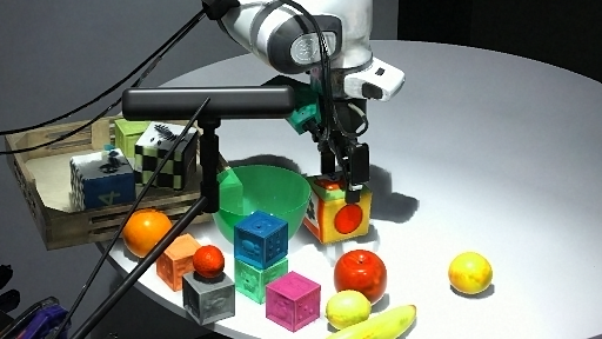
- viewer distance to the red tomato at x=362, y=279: 217 centimetres.
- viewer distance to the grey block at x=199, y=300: 215 centimetres.
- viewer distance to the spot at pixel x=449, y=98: 278 centimetres.
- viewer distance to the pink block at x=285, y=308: 216 centimetres.
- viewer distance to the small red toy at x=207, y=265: 215 centimetres.
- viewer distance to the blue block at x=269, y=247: 219 centimetres.
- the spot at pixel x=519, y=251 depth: 235 centimetres.
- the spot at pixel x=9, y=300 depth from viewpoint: 227 centimetres.
